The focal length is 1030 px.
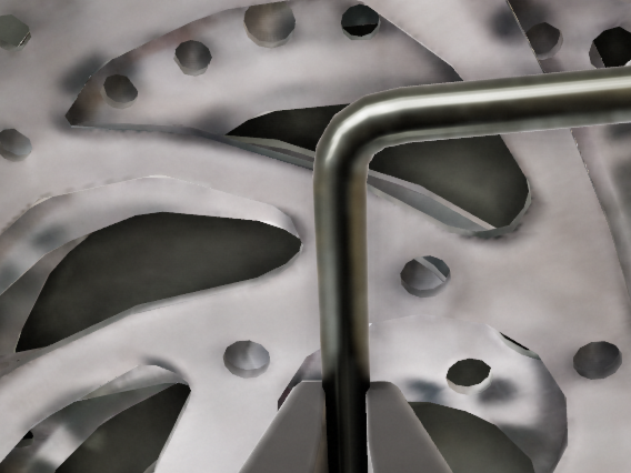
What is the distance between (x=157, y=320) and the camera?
12.4cm

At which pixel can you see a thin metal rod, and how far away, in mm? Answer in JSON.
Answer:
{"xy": [347, 374], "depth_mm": 105}

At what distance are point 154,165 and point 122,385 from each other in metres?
0.034

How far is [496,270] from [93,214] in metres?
0.047

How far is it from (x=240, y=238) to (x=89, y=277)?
0.021 meters

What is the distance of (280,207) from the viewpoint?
11.5 centimetres

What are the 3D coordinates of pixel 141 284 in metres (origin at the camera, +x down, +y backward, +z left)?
(0.006, -0.133, 0.022)

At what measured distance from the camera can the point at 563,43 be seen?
0.346 feet

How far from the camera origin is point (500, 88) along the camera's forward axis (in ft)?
0.294

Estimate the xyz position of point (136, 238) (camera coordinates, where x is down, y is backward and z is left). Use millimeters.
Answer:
(0, -129, 22)

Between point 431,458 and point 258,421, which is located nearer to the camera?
point 431,458

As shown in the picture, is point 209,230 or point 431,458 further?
point 209,230

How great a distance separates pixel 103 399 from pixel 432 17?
0.068 m

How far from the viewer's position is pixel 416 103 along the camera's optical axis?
9.0cm

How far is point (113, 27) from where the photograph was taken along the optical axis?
0.345 ft

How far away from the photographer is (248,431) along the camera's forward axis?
13.3cm

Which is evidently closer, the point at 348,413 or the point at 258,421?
the point at 348,413

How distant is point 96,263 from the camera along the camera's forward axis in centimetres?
13.1
